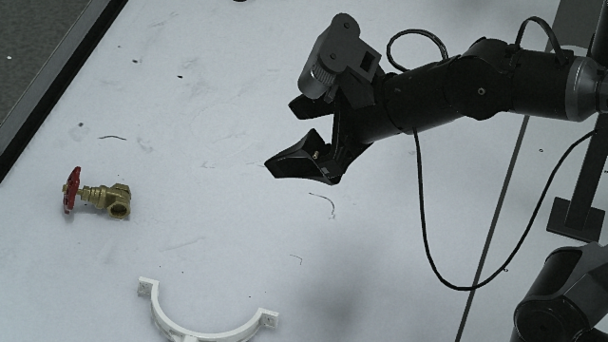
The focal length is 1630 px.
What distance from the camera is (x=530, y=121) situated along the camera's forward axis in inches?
78.02

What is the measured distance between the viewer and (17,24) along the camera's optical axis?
6.037 feet

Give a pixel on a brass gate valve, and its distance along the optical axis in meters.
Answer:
[119,201], 1.735 meters

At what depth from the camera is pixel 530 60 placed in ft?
4.62

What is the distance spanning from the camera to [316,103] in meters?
1.59

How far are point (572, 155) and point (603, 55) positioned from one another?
0.16 m

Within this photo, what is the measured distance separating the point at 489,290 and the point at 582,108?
0.40 metres

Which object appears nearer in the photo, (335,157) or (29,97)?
(335,157)

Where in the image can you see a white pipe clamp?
(258, 320)

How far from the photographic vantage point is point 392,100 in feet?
4.84

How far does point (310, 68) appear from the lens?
4.745ft

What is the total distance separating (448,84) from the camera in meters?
1.43

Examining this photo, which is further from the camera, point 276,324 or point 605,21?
point 605,21

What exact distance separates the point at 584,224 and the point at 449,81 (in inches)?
18.12

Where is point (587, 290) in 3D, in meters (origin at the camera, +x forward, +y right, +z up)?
(1.484, 0.258, -0.109)

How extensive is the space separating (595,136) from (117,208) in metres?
0.52

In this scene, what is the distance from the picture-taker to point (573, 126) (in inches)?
78.11

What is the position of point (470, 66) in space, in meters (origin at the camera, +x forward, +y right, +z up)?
(1.416, 0.145, 0.090)

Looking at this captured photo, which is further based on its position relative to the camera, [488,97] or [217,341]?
[217,341]
